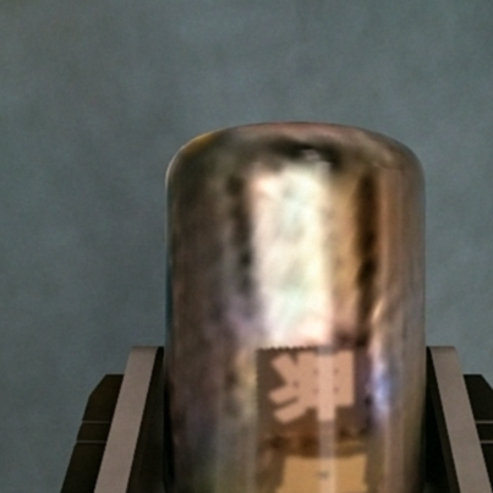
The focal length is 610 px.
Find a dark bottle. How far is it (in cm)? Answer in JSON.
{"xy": [286, 208], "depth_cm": 9.5}
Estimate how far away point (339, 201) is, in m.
0.096
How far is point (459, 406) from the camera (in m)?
0.108
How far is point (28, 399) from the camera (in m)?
0.266
